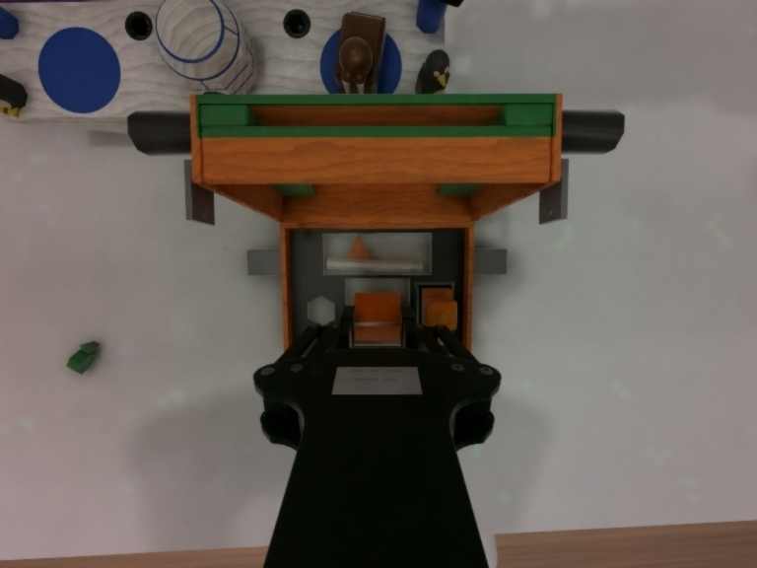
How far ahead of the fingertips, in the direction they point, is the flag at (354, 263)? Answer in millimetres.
26 mm
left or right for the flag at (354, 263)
Left
